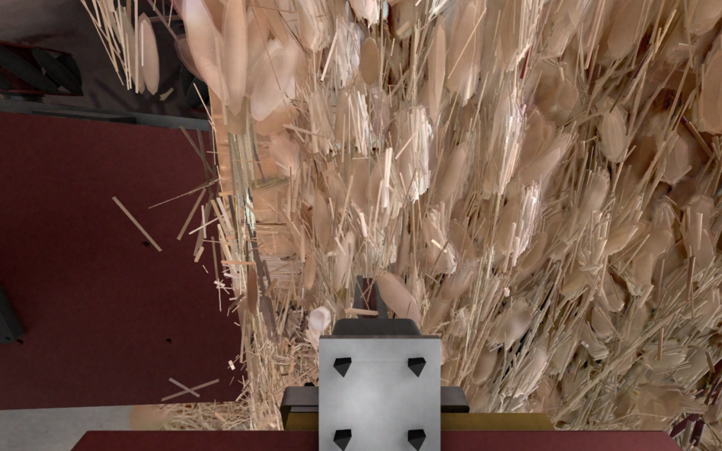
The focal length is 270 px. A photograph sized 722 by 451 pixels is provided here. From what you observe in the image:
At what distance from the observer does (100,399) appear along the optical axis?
520 millimetres

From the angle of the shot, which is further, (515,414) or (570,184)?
(570,184)

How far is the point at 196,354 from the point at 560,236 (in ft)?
1.943

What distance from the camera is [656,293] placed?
179 millimetres

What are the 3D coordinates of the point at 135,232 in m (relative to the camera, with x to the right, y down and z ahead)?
(-0.333, 0.011, 0.396)

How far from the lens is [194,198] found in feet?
1.265

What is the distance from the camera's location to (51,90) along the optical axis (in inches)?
18.94

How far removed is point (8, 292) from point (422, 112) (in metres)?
0.653

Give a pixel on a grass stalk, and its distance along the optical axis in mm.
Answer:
(367, 51), 101 mm

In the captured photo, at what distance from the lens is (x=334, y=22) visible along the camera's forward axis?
0.461ft

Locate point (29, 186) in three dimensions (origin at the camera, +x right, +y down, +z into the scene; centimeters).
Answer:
(-43.8, -5.2, 35.6)

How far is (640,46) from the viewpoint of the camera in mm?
178

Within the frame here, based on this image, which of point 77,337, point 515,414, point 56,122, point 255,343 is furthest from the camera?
point 77,337

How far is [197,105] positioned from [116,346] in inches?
17.84

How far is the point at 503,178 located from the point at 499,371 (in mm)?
191

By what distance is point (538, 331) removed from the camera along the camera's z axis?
8.95 inches

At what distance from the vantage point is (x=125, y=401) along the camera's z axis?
52.9cm

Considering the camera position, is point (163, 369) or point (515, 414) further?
point (163, 369)
